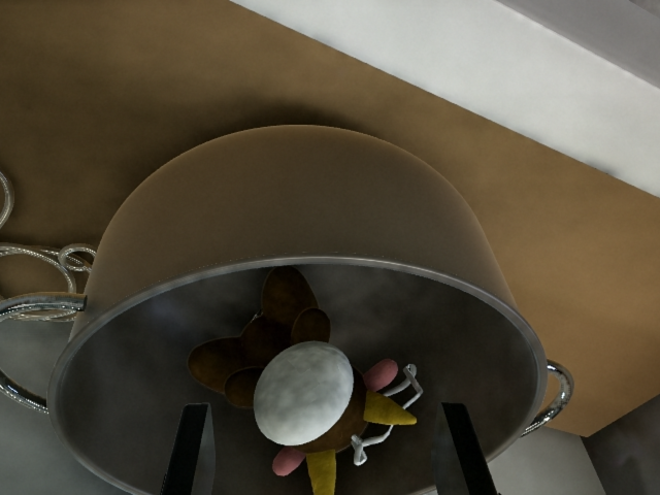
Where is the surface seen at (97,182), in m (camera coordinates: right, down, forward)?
(-0.065, -0.018, 0.168)

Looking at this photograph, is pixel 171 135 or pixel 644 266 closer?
pixel 171 135

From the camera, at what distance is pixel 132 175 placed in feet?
0.552

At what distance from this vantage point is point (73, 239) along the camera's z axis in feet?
0.602

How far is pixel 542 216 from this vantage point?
0.636 ft

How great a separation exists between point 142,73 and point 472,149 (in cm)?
9.1

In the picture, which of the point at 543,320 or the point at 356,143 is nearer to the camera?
the point at 356,143

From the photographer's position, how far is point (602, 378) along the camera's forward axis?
26.1cm

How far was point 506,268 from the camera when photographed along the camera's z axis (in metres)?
0.210

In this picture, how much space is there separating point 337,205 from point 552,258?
0.115 meters

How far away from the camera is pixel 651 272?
0.705 feet

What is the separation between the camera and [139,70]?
146mm

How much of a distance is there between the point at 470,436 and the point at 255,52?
10.2cm

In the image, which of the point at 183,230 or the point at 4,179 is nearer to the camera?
the point at 183,230

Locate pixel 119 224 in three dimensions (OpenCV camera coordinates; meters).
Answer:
(-0.049, -0.005, 0.139)

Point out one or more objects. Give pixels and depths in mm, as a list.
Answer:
- brown white toy (304, 365): 164 mm

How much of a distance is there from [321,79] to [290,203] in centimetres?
4.8

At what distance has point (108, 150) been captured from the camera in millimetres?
161
